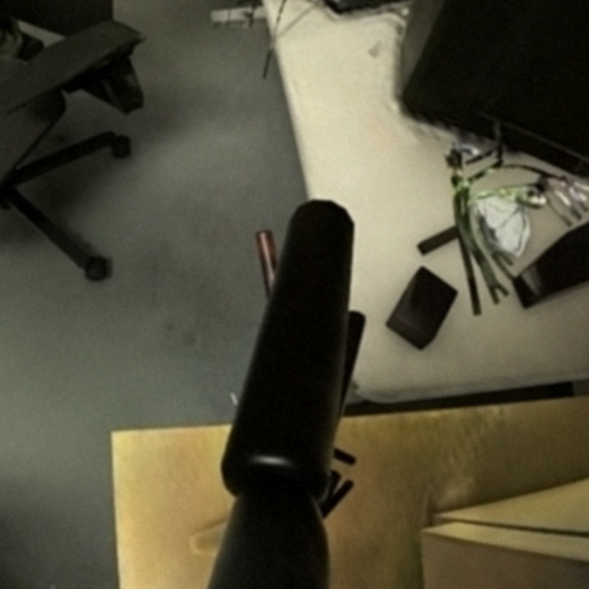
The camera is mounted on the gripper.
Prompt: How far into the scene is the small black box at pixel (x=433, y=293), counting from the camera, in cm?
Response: It's 47.8 cm away.

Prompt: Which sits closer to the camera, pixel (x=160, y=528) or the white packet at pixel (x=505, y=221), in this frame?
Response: That's pixel (x=160, y=528).

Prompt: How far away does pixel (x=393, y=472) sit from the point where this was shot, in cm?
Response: Depth: 27.5 cm.

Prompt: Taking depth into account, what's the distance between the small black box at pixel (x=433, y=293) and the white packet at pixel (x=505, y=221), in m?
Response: Approximately 0.158 m.

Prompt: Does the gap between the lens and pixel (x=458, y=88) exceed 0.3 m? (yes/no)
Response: Yes.

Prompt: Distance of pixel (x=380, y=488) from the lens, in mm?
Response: Estimated at 271 mm.

